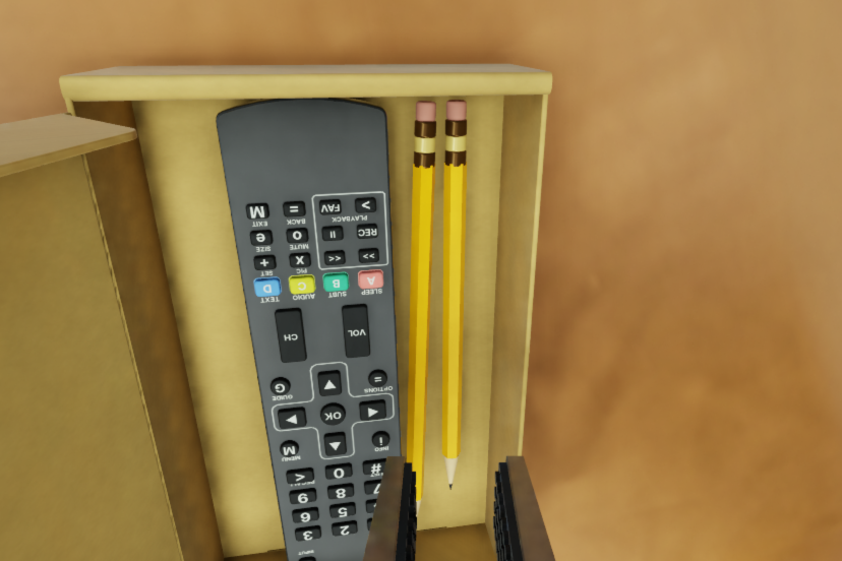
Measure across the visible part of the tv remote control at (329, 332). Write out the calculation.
Real span ~ 4.8 cm
Edge pixels: (252, 345), (396, 322)
Span in the image = sqrt((396 - 252)**2 + (345 - 322)**2) = 146 px
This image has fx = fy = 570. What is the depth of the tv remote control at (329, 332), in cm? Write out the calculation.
Distance from the camera = focal length * real span / span in the image = 570 * 4.8 / 146 = 18.7 cm
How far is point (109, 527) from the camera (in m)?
0.15
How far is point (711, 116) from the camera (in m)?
0.21
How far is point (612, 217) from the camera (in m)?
0.22
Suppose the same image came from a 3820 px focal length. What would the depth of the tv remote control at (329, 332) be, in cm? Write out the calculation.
Distance from the camera = focal length * real span / span in the image = 3820 * 4.8 / 146 = 125.6 cm
